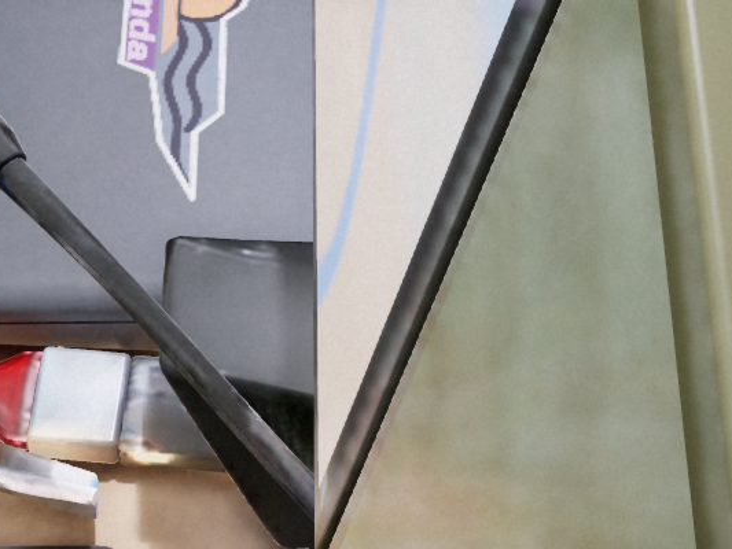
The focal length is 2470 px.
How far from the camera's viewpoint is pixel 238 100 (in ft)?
2.73

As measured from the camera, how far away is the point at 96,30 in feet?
2.80

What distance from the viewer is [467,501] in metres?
0.48

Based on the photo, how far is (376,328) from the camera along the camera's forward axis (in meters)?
0.59

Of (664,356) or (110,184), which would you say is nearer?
(664,356)

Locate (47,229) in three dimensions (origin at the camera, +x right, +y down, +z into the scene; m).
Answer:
(-0.092, -0.013, 0.713)

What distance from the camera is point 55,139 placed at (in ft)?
2.71

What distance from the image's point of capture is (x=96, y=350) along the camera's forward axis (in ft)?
2.66

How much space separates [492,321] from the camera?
0.48 m

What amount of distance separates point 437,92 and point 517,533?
0.469ft

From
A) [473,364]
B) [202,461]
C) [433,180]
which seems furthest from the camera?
[202,461]

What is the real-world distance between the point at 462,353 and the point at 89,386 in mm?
304

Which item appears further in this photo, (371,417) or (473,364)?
(371,417)

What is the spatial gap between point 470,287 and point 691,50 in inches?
4.92

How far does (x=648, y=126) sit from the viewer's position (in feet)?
1.29

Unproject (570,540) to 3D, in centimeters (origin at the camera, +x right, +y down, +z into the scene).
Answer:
(3.4, 4.4, 40.7)

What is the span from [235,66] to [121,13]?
0.05 metres

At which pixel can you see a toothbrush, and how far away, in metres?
(25, 468), 0.758 metres
